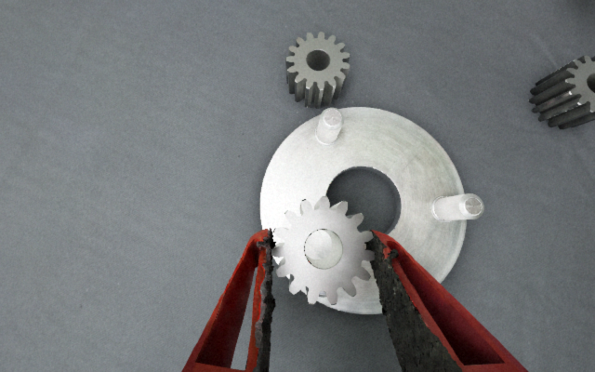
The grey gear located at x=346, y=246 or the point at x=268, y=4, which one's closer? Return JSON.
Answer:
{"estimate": "grey gear located at x=346, y=246"}
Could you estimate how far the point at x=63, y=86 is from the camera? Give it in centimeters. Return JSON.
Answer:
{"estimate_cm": 17.5}
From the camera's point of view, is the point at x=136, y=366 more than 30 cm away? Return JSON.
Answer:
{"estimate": false}
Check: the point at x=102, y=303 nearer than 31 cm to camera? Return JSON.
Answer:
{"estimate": true}
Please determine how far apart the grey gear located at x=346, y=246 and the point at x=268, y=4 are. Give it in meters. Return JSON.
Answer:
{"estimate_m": 0.200}
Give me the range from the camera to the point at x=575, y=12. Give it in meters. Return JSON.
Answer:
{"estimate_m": 0.190}
